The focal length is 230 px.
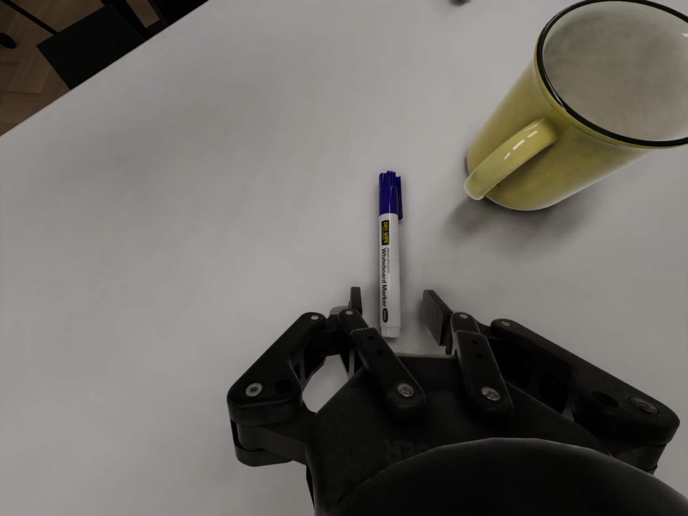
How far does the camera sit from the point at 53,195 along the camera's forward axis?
206mm

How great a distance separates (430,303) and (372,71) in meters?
0.235

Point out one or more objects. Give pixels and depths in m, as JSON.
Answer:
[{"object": "yellow cup", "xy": [618, 73], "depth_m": 0.148}, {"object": "white marker", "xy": [390, 231], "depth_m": 0.174}]

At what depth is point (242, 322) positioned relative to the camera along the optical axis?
0.584ft

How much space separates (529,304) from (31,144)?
47.1cm

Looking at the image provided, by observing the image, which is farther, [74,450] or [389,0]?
[389,0]

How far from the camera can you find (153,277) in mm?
188

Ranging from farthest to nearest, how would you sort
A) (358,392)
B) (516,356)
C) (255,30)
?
1. (255,30)
2. (516,356)
3. (358,392)

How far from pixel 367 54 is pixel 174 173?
8.84 inches

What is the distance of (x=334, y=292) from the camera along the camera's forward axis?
18.1cm

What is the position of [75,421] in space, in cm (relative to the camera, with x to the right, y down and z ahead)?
(-19.7, 12.0, 16.6)

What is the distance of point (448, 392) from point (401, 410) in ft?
0.074

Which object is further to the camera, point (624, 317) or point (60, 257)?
point (60, 257)

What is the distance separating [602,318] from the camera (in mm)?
172

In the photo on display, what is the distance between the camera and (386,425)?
6.5 cm

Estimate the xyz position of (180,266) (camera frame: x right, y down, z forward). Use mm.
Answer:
(-136, 7, 189)

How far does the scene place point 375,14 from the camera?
245 mm

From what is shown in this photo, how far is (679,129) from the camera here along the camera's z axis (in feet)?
0.391
